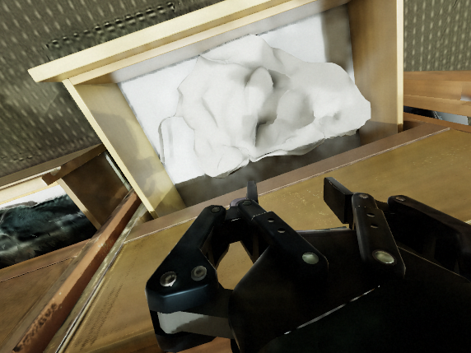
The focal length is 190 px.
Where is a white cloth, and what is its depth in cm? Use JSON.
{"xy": [268, 91], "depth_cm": 43.4}
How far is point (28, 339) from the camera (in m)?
0.236
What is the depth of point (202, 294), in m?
0.066
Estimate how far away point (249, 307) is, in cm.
5.9
